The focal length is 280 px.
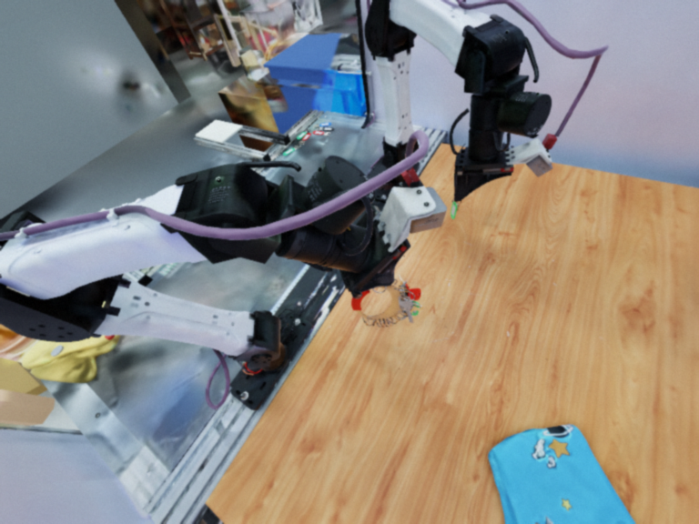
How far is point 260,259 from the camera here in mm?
264

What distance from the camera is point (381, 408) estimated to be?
1.696 feet

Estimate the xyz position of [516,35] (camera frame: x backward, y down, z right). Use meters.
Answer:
(-0.396, -0.324, 0.238)

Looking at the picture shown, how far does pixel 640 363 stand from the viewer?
0.496 m

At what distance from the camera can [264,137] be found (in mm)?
1124

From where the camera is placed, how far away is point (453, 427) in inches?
19.04

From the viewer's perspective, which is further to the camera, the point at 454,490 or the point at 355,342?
the point at 355,342

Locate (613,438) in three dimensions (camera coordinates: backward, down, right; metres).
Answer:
(-0.444, 0.281, 0.423)

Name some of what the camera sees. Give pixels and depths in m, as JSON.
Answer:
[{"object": "keyring", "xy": [398, 308], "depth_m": 0.503}, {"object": "black cable", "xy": [363, 62], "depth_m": 0.940}]

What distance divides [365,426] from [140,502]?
1.362 ft

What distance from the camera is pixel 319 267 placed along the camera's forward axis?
381 millimetres

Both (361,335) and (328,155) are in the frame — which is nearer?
(361,335)

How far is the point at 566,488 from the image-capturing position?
1.339 feet

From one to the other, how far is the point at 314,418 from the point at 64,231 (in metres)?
0.464

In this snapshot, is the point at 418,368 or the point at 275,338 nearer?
the point at 275,338

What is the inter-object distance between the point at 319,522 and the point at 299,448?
10.7cm

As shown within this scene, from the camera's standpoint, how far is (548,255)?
25.43 inches

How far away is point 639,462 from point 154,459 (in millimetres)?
818
